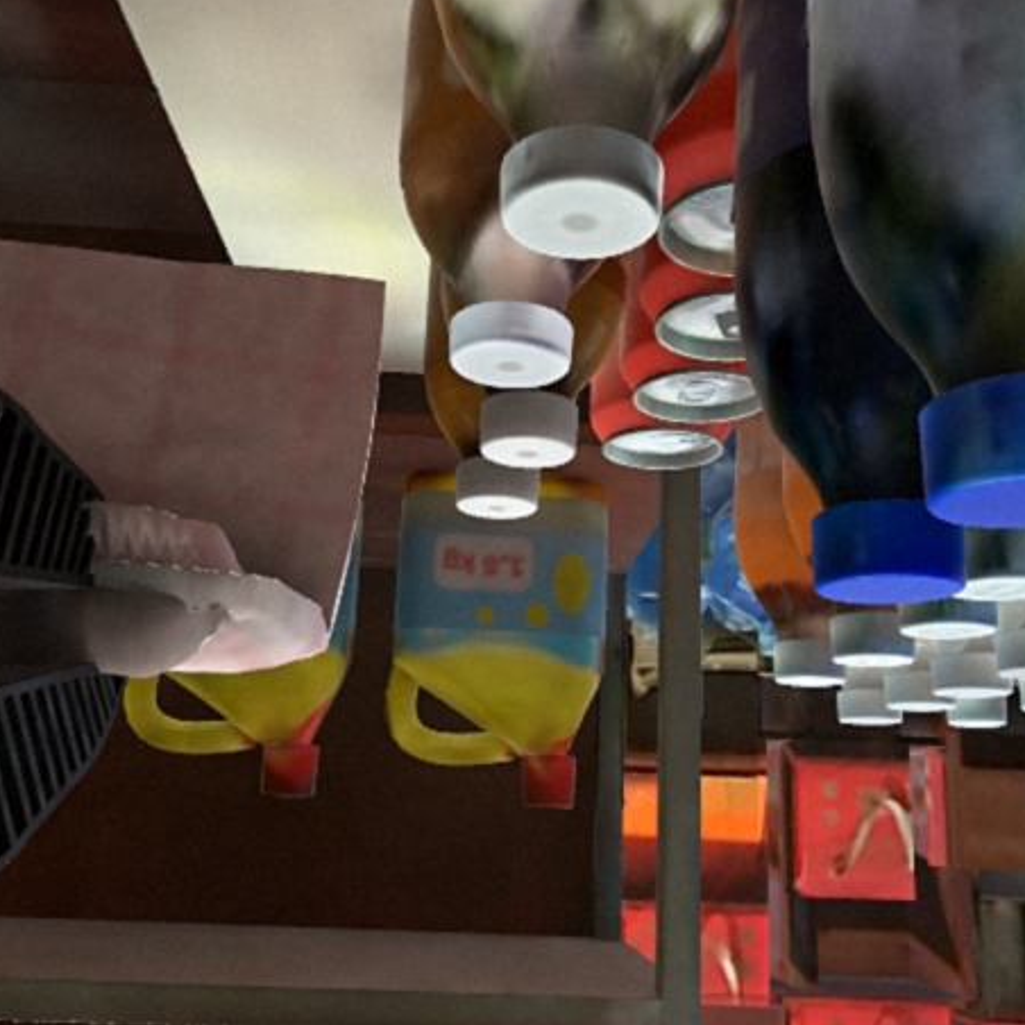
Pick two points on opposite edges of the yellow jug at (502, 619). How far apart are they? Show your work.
Physical size ≈ 15.1 cm
Endpoints: (394, 614), (605, 625)
Size in the image = √((605 − 394)² + (625 − 614)²) = 211 px
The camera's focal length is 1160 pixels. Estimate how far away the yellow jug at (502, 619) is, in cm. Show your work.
Distance = focal length × physical size / size in the image = 1160 × 15.1 / 211 = 83.0 cm
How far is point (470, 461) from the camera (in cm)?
43.1
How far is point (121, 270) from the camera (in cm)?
20.4
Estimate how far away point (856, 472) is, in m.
0.234
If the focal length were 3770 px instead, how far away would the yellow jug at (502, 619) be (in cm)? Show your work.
Distance = focal length × physical size / size in the image = 3770 × 15.1 / 211 = 269.8 cm
